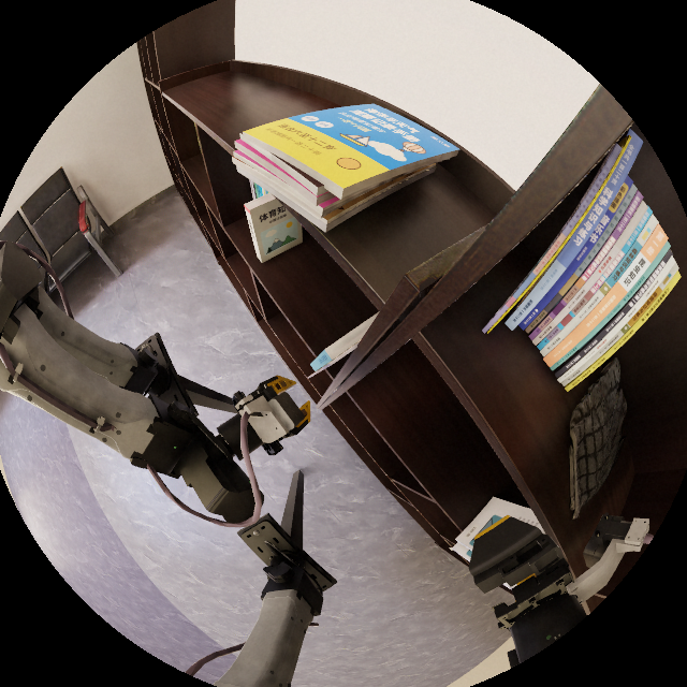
Give me the depth of the gray checked cloth at (602, 453). Reply in plain English. Answer: The gray checked cloth at (602, 453) has a depth from the camera of 0.18 m.
Tell me if the blue yellow book at (347, 154) is beyond 0.1 m from the camera. Answer: yep
Pixel (448, 408): more than 0.3 m from the lens or not? Answer: yep
Give me the range from the camera to pixel (106, 355). Reply in plain English. Answer: The depth of pixel (106, 355) is 0.22 m.
Camera-to-pink book at (249, 152) range? Reply in plain English. Answer: The pink book at (249, 152) lies at roughly 0.22 m from the camera.
Okay, how far behind the multicoloured book at (532, 274) does pixel (253, 413) sit? Reply in plain English. Answer: The difference in camera distance, pixel (253, 413) minus the multicoloured book at (532, 274), is 0.11 m.
Quick one: depth of the orange book at (602, 311)? Reply in plain English. Answer: Relative to the camera, the orange book at (602, 311) sits at a depth of 0.15 m.
